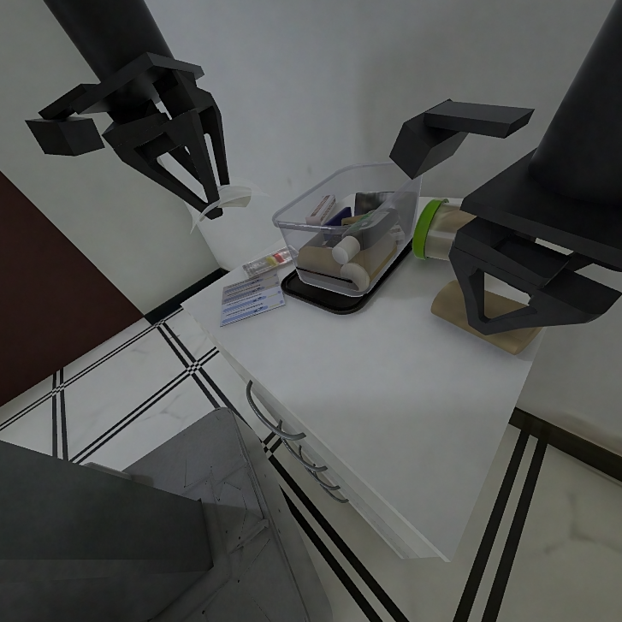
- How far is the clear plastic kit box at 346,251 from me, looking through this camera? Report lengths in metres. Format: JSON
- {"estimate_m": 0.230}
- How much distance lies between the white square sheet at 236,192 and the spot at pixel 590,105, point to point? Report lengths in metres. Format: JSON
- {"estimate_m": 0.225}
- Guess how far the black case lid at 302,289 is from the lens. Report lengths in metres. Format: JSON
- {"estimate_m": 0.312}
- Work out how far the clear flat packet at 281,258 is from the camera's viewpoint. Report lengths in metres. Format: JSON
- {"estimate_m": 0.383}
